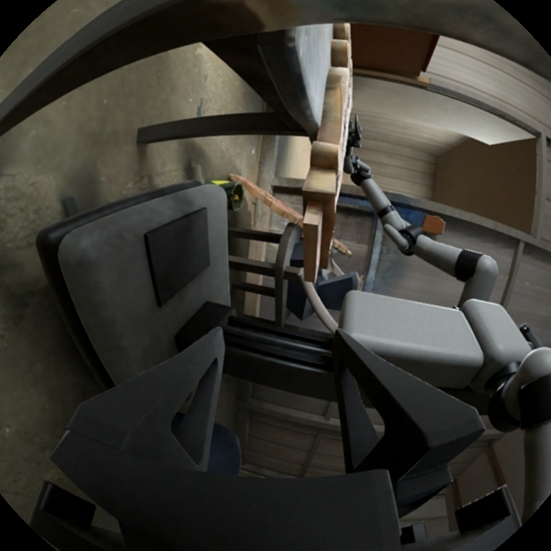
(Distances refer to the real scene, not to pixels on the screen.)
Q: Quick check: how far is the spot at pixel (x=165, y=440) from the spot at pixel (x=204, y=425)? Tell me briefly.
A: 3.7cm or so.
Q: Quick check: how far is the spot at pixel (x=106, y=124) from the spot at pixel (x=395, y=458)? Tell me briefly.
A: 64.1cm or so.
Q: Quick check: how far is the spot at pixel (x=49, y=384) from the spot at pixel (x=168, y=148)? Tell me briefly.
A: 68.6cm or so.
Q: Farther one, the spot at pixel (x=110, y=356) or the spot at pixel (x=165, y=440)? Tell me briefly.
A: Farther: the spot at pixel (x=110, y=356)
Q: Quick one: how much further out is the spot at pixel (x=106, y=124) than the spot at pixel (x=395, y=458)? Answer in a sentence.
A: It's 32.4cm deeper.
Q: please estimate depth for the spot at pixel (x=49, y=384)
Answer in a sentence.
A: That's 33.0cm.
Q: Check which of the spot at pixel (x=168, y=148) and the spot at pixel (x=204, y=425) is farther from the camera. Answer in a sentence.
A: It's the spot at pixel (x=168, y=148).
